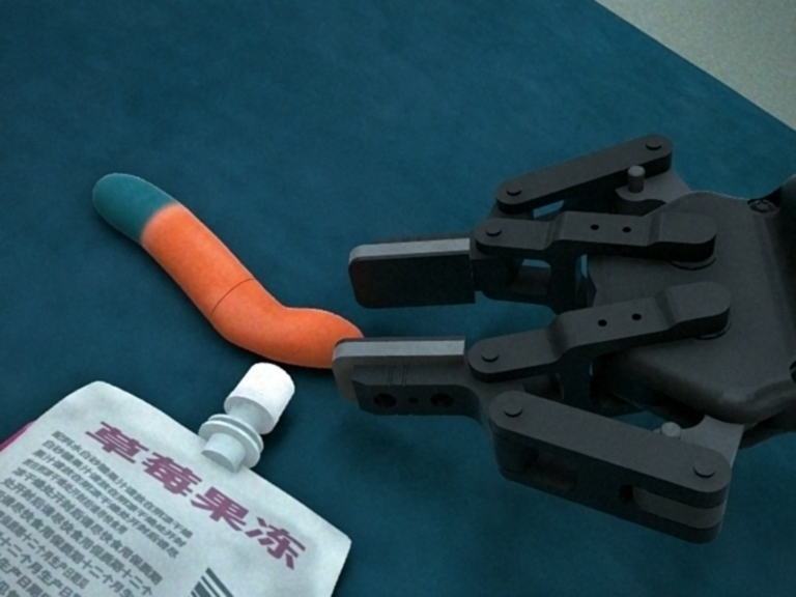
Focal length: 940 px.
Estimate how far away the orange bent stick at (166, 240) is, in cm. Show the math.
Actual size: about 1.8 cm
Edges: (152, 255), (192, 214)
Size in pixels = sqrt((192 - 152)^2 + (255 - 214)^2) = 57 px
Distance from the camera = focal length * actual size / size in pixels = 940 * 1.8 / 57 = 29.7 cm
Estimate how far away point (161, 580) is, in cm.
21.0
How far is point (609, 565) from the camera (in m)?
0.28
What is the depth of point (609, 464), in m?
0.22
